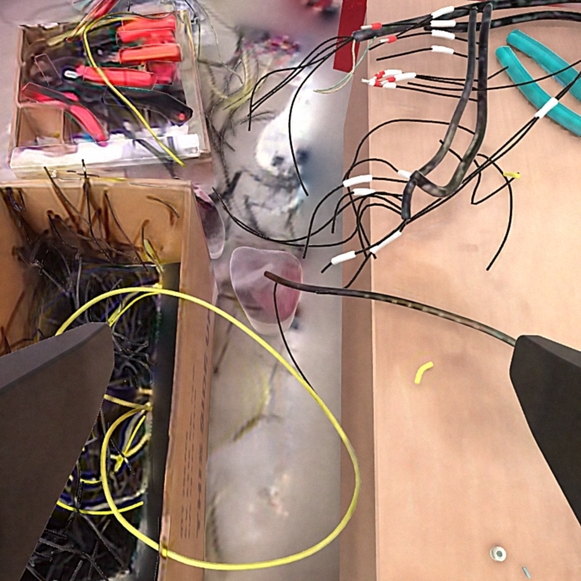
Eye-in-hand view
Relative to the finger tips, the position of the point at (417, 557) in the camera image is lower.
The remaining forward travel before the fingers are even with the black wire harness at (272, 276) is 0.311 m.
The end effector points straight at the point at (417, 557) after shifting 0.079 m to the right and 0.232 m down.
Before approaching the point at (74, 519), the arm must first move 0.190 m to the left and 0.298 m down.
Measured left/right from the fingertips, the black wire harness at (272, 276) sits 0.018 m to the left.
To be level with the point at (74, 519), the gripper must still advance 0.239 m.
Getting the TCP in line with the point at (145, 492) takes 0.139 m to the left and 0.305 m down.
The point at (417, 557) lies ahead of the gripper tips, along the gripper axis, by 0.143 m.
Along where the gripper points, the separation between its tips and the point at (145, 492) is 0.277 m.
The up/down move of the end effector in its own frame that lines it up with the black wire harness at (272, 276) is 0.100 m down.
